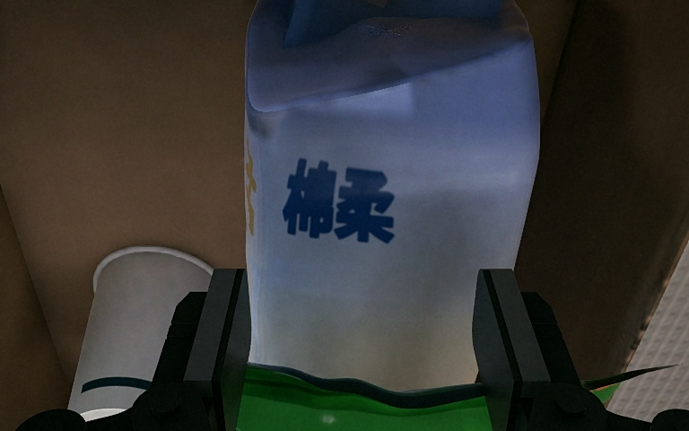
### So how far away from us is the surface at 406,122 in this picture? Don't use digits.
twenty-one centimetres

### So how far away from us is the surface at 421,57 in this picture? Don't use digits.
twenty-two centimetres

### So how far away from us is the surface at 28,381 in this picture? Don't use digits.
thirty-eight centimetres

### So how far away from us is the surface at 430,312 in this picture? Don't use digits.
twenty-four centimetres

### So how far away from us is the surface at 437,346 in this picture? Don't use digits.
twenty-five centimetres

